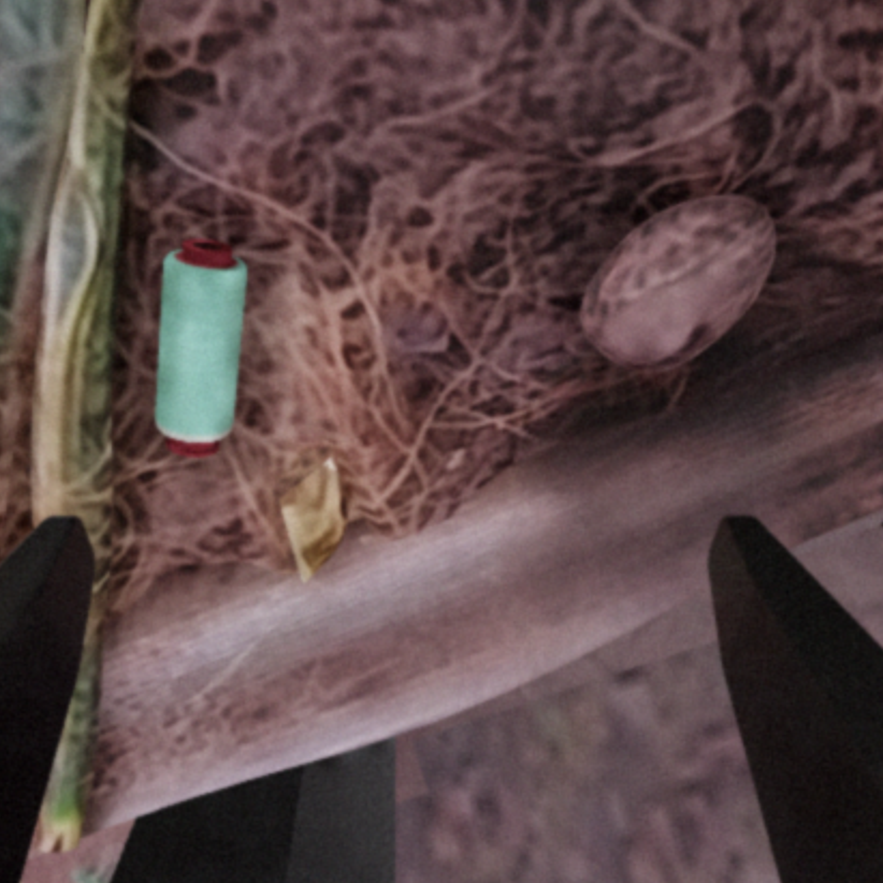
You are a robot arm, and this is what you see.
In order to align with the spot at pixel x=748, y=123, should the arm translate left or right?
right
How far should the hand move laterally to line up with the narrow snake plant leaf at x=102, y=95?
left: 7 centimeters
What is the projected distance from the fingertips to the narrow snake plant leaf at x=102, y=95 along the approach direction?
12 centimeters
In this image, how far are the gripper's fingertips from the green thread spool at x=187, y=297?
12 centimeters
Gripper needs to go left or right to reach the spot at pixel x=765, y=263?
right
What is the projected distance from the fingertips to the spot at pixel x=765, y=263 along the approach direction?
10 centimeters
